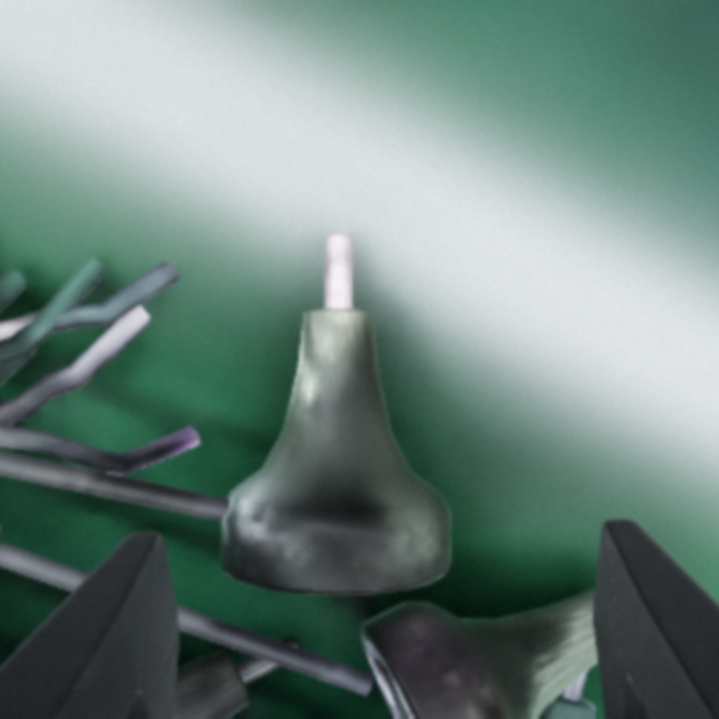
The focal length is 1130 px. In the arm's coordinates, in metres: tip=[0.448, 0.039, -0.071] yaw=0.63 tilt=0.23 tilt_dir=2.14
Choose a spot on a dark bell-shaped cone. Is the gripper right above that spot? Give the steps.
Dark bell-shaped cone: at (290, 520)
Spot straight below the gripper: (382, 532)
Error right in the picture ≈ -0.010 m
Error up in the picture ≈ 0.001 m
Picture right, in the arm's axes = (cos(yaw), sin(yaw)) = (cos(0.63), sin(0.63)) = (0.808, 0.589)
Picture up, in the arm's axes = (-sin(yaw), cos(yaw)) = (-0.589, 0.808)
Move = error right × picture right + error up × picture up = -0.010 × (0.808, 0.589) + 0.001 × (-0.589, 0.808) = (-0.009, -0.005) m
New position = tip + move = (0.448, 0.039) + (-0.009, -0.005) = (0.439, 0.034) m
Length of the move = √((-0.009)² + (-0.005)²) = 0.010 m
Lined up (within 0.02 m)? 0.010 < 0.02, so yes
